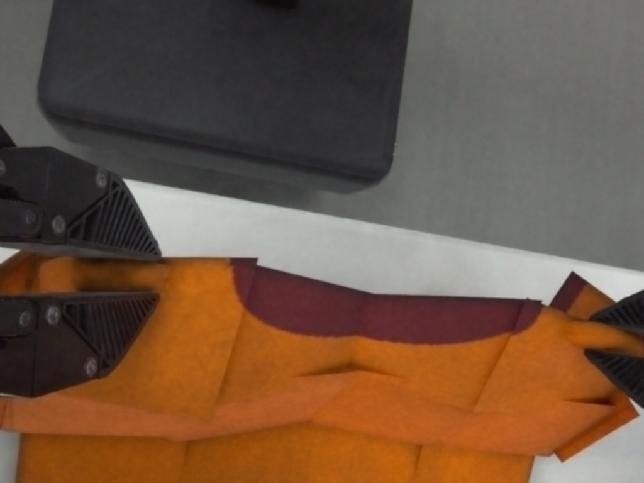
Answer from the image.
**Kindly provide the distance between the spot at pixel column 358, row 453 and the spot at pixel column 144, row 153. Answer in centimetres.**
70.0

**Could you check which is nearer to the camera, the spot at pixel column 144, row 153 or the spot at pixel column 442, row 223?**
spot at pixel column 144, row 153

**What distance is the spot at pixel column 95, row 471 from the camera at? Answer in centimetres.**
27.1

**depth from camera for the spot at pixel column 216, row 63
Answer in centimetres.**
80.5

